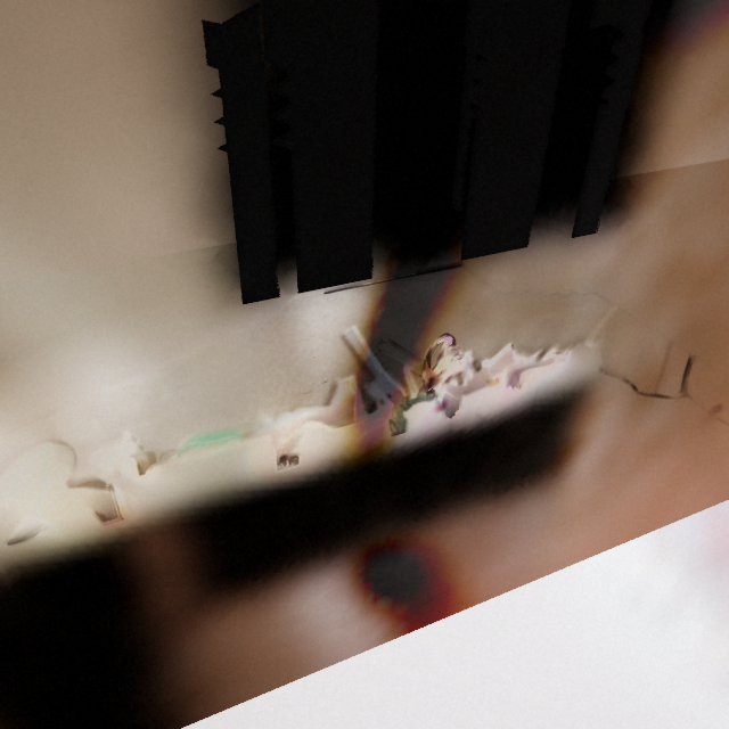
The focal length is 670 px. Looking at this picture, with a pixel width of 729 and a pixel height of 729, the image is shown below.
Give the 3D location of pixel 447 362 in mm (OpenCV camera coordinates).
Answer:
(171, -4, 1387)

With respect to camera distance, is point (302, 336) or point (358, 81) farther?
point (302, 336)

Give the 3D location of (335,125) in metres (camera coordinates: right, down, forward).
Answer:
(-0.044, -0.359, 1.009)

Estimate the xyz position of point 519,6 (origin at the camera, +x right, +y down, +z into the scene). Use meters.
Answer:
(0.239, -0.551, 1.031)

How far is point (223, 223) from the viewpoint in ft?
3.337

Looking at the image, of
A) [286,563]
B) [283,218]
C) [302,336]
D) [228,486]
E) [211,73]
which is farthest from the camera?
[286,563]

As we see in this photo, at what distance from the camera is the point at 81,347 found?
3.371 feet

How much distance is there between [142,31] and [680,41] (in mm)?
929

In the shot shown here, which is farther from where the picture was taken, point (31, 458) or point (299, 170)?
point (31, 458)

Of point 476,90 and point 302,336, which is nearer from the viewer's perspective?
point 476,90

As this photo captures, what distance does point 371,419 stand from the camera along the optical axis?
4.538 feet

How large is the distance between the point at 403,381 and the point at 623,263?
552mm

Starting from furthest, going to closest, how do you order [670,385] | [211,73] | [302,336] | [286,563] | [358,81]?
[670,385]
[286,563]
[302,336]
[358,81]
[211,73]

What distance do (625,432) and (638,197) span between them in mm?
720

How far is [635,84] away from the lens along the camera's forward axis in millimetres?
1206

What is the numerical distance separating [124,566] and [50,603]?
14.7 centimetres

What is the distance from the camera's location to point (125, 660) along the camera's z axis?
1461 millimetres

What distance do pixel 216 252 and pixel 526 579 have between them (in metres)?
1.493

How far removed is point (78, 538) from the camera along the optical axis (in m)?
1.224

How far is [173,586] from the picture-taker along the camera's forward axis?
1.400 m

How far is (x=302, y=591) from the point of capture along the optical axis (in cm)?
159.9

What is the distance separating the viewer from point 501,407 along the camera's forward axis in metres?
1.542

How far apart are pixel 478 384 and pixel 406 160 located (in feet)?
1.843
